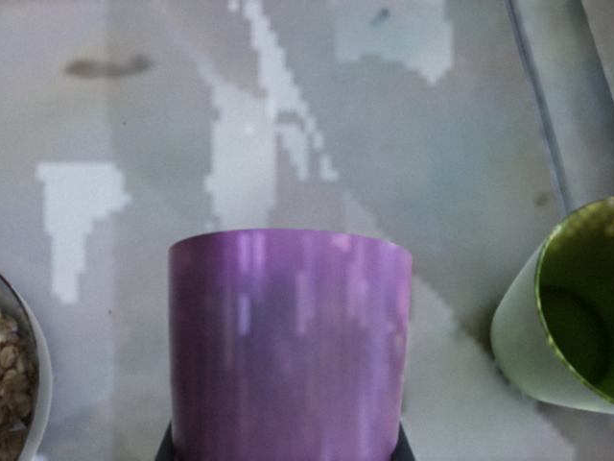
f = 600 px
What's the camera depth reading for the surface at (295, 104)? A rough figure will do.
The depth is 33 centimetres.
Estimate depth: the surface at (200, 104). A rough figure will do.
It's 32 centimetres away.
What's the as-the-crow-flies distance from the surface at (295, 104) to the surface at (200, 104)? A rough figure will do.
5 centimetres or so.
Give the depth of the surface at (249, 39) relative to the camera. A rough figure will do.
Approximately 34 centimetres.
